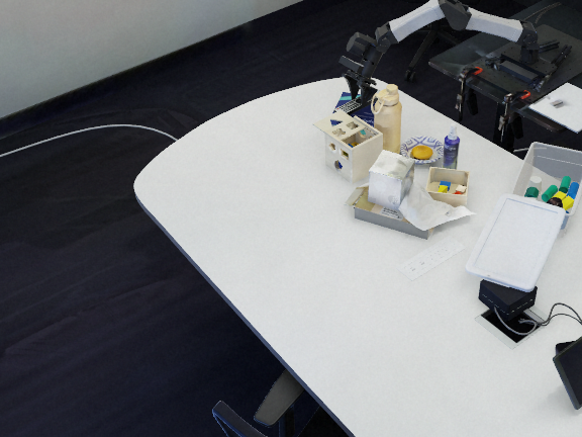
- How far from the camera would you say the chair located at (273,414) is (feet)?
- ~8ft
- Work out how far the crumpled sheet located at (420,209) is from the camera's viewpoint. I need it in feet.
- ~9ft
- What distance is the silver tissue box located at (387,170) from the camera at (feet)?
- ~9ft
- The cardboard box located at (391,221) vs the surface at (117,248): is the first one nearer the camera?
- yes
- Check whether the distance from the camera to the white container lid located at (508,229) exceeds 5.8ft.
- yes
